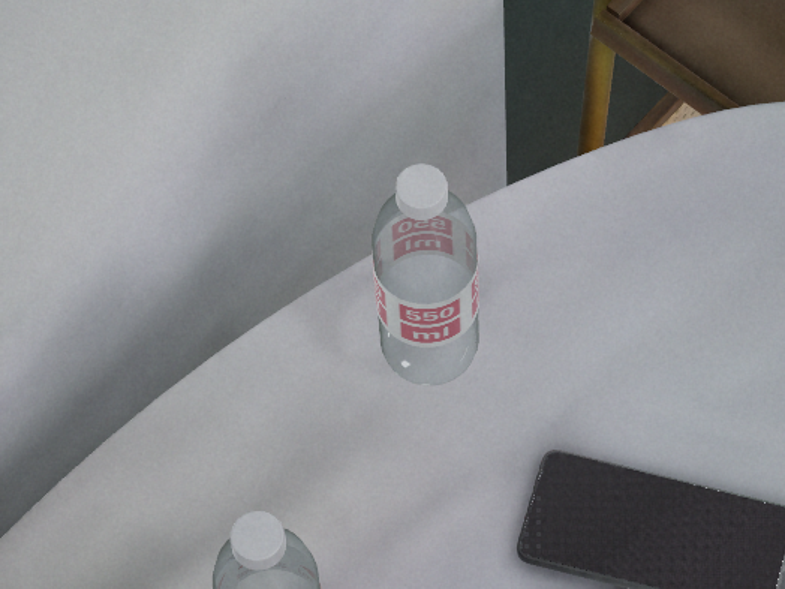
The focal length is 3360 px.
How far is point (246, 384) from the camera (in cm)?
209.8
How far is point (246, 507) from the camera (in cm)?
206.1
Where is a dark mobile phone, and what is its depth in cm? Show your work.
Pixel: (632, 549)
Edge pixels: (529, 503), (784, 566)
Apparent size = sqrt((784 - 529)^2 + (566 - 503)^2) = 263 px
Real size ≈ 15.9 cm
Distance = focal length * real size / apparent size = 3360 * 15.9 / 263 = 203.1 cm
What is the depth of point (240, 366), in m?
2.103
